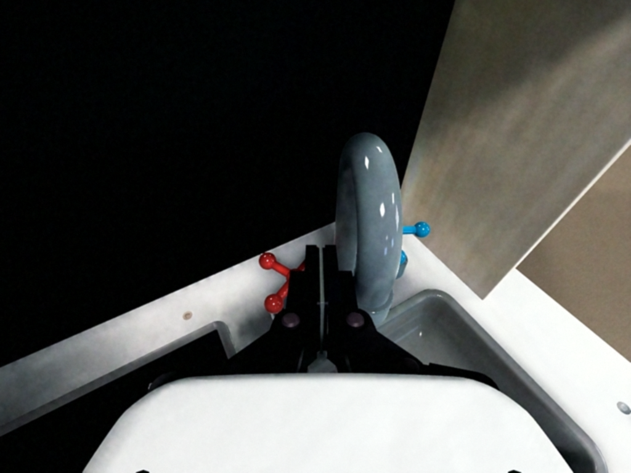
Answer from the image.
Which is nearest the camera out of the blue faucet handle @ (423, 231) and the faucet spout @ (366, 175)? the faucet spout
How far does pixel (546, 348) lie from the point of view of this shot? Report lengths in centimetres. 23.0 cm
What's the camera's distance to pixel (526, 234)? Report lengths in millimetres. 198 mm
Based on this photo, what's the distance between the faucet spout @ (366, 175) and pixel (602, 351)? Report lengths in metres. 0.264 m
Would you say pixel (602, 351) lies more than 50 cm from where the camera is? no
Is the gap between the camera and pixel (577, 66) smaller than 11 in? yes
